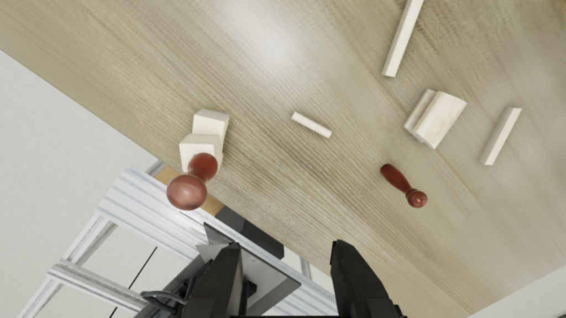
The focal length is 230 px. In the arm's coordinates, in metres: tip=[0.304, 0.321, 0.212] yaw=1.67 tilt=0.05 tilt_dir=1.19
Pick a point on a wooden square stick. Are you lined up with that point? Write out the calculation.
Wooden square stick: pixel (404, 31)
Where the gripper would land: (279, 155)
Error right in the picture ≈ 0.117 m
Error up in the picture ≈ 0.129 m
Picture right, in the arm's axes = (cos(yaw), sin(yaw)) = (cos(1.67), sin(1.67)) = (-0.099, 0.995)
Picture up, in the arm's axes = (-sin(yaw), cos(yaw)) = (-0.995, -0.099)
Move = error right · picture right + error up · picture up = 0.117 · (-0.099, 0.995) + 0.129 · (-0.995, -0.099) = (-0.140, 0.104) m
New position = tip + move = (0.304, 0.321) + (-0.140, 0.104) = (0.164, 0.425) m
Distance to move = √((-0.140)² + 0.104²) = 0.174 m
Lined up (within 0.02 m)? 0.174 ≥ 0.02, so no
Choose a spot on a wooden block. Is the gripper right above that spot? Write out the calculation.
Wooden block: pixel (425, 130)
Where the gripper would land: (279, 155)
Error right in the picture ≈ 0.150 m
Error up in the picture ≈ 0.038 m
Picture right, in the arm's axes = (cos(yaw), sin(yaw)) = (cos(1.67), sin(1.67)) = (-0.099, 0.995)
Picture up, in the arm's axes = (-sin(yaw), cos(yaw)) = (-0.995, -0.099)
Move = error right · picture right + error up · picture up = 0.150 · (-0.099, 0.995) + 0.038 · (-0.995, -0.099) = (-0.053, 0.145) m
New position = tip + move = (0.304, 0.321) + (-0.053, 0.145) = (0.251, 0.466) m
Distance to move = √((-0.053)² + 0.145²) = 0.154 m
Lined up (within 0.02 m)? 0.154 ≥ 0.02, so no
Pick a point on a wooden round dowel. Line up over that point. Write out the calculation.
Wooden round dowel: pixel (295, 115)
Where the gripper would land: (279, 155)
Error right in the picture ≈ 0.017 m
Error up in the picture ≈ 0.052 m
Picture right, in the arm's axes = (cos(yaw), sin(yaw)) = (cos(1.67), sin(1.67)) = (-0.099, 0.995)
Picture up, in the arm's axes = (-sin(yaw), cos(yaw)) = (-0.995, -0.099)
Move = error right · picture right + error up · picture up = 0.017 · (-0.099, 0.995) + 0.052 · (-0.995, -0.099) = (-0.053, 0.012) m
New position = tip + move = (0.304, 0.321) + (-0.053, 0.012) = (0.251, 0.333) m
Distance to move = √((-0.053)² + 0.012²) = 0.054 m
Lined up before moving (within 0.02 m)? 0.054 ≥ 0.02, so no
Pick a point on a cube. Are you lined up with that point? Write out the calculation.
Cube: pixel (199, 146)
Where the gripper would land: (279, 155)
Error right in the picture ≈ -0.072 m
Error up in the picture ≈ 0.036 m
Picture right, in the arm's axes = (cos(yaw), sin(yaw)) = (cos(1.67), sin(1.67)) = (-0.099, 0.995)
Picture up, in the arm's axes = (-sin(yaw), cos(yaw)) = (-0.995, -0.099)
Move = error right · picture right + error up · picture up = -0.072 · (-0.099, 0.995) + 0.036 · (-0.995, -0.099) = (-0.029, -0.075) m
New position = tip + move = (0.304, 0.321) + (-0.029, -0.075) = (0.275, 0.246) m
Distance to move = √((-0.029)² + (-0.075)²) = 0.080 m
Lined up (within 0.02 m)? 0.080 ≥ 0.02, so no
